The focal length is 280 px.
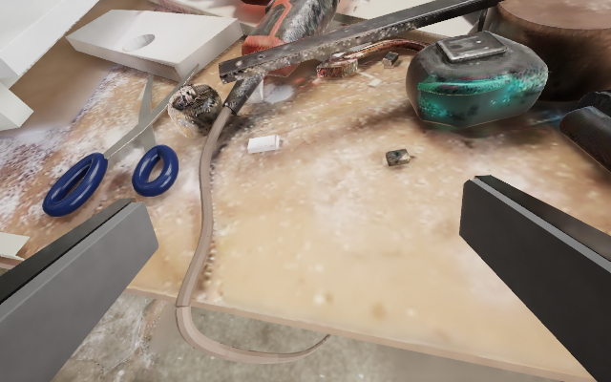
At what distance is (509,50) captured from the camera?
6.07 inches

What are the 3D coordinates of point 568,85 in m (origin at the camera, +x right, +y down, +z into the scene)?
(0.154, -0.062, 0.162)

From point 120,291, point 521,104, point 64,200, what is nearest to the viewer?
point 120,291

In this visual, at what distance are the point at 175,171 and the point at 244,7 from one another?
0.806 feet

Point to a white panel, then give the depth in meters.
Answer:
(129,44), 0.310 meters

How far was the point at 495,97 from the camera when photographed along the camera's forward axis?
151 millimetres

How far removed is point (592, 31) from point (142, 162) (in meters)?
0.270

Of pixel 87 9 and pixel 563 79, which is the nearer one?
pixel 563 79

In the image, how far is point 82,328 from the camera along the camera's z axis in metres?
0.050

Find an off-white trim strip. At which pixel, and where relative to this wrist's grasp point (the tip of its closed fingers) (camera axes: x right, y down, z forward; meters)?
(11,240), offset (-0.182, 0.024, 0.099)

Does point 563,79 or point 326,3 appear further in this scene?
point 326,3

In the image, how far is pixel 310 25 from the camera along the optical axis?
0.714 ft

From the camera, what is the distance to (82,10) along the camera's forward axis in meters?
0.267

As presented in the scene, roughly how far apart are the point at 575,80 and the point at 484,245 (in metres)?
0.168

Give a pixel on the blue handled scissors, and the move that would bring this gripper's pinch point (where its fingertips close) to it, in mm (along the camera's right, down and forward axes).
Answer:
[94, 171], offset (-149, -20, 122)

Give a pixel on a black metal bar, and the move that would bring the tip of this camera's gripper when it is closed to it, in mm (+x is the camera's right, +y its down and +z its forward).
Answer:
(404,22), offset (60, -108, 93)

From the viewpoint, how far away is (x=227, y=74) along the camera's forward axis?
6.49 inches

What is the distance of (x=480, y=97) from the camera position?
14.9 cm

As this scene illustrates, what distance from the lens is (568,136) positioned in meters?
0.153

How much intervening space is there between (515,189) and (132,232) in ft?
0.289

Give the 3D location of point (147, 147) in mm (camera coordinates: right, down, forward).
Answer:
(-119, -33, 208)
